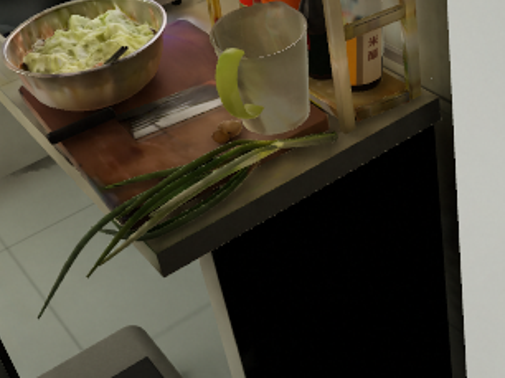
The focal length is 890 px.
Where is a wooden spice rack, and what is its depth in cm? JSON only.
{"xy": [390, 93], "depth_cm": 141.0}
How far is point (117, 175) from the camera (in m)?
1.302
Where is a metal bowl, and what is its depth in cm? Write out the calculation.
Location: (119, 86)
Edges: (18, 77), (164, 28)
Span in the image = sqrt((164 - 18)^2 + (77 - 28)^2) = 154 px
True span ≈ 24.4 cm
Distance from the camera = focal length * true span / span in the image = 890 * 24.4 / 154 = 141.0 cm
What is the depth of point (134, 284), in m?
2.290
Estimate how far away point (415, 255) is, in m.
1.557
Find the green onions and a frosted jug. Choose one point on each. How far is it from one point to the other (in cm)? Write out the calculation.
Green onions: pixel (179, 192), depth ≈ 123.4 cm
Frosted jug: pixel (243, 76), depth ≈ 125.7 cm
Difference in the image plane ≈ 18.3 cm
Depth difference = 125.7 - 123.4 = 2.3 cm
Distance = sqrt(difference in the image plane^2 + depth difference^2) = sqrt(18.3^2 + 2.3^2) = 18.4 cm
